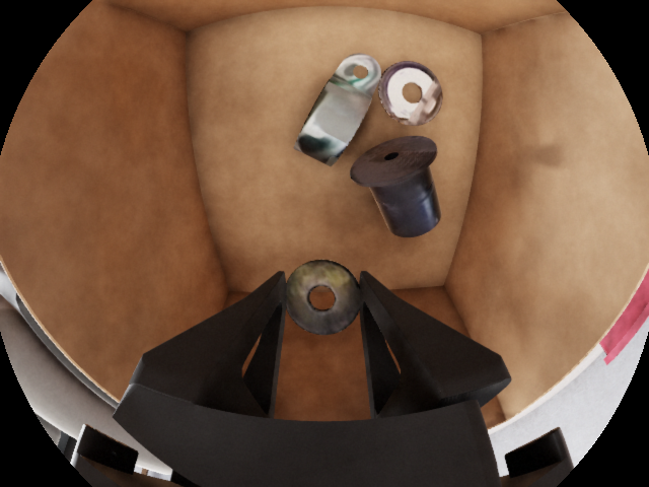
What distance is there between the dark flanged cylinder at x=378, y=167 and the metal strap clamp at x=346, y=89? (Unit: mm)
approx. 46 mm
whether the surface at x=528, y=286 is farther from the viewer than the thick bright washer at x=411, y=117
no
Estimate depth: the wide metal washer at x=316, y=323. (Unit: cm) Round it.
approx. 11 cm
